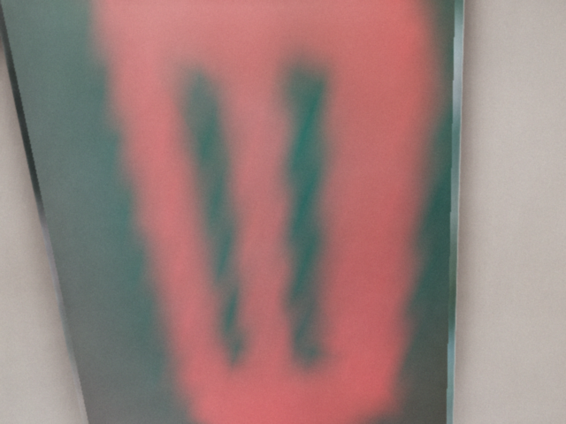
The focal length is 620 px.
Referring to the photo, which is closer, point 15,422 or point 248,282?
point 248,282

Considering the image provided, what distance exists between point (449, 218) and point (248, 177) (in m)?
0.036

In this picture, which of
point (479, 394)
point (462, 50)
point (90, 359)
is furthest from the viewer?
point (479, 394)

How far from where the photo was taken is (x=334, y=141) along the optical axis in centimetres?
10.5

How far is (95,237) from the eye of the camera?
0.111 metres

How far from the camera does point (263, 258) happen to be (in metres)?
0.113

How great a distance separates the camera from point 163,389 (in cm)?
12.5

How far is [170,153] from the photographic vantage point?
0.345 ft

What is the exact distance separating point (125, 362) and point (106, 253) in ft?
0.079

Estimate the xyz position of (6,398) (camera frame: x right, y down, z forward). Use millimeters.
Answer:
(-64, 43, 145)

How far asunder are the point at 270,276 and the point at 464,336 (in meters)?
0.052

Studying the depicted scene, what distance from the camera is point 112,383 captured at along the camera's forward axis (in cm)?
12.4

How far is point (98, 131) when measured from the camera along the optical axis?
103 millimetres

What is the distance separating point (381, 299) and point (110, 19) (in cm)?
6.8

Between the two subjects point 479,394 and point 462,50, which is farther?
point 479,394

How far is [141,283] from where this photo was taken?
11.5 cm

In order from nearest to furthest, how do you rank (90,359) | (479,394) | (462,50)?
1. (462,50)
2. (90,359)
3. (479,394)

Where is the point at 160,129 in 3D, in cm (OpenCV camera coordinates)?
(-2.0, -1.4, 10.3)

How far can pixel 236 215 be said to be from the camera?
110 millimetres

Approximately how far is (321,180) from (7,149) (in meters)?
0.062

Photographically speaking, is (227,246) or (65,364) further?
(65,364)

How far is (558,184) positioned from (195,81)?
0.075m

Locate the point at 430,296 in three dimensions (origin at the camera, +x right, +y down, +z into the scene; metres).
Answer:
(0.028, 0.016, 0.117)
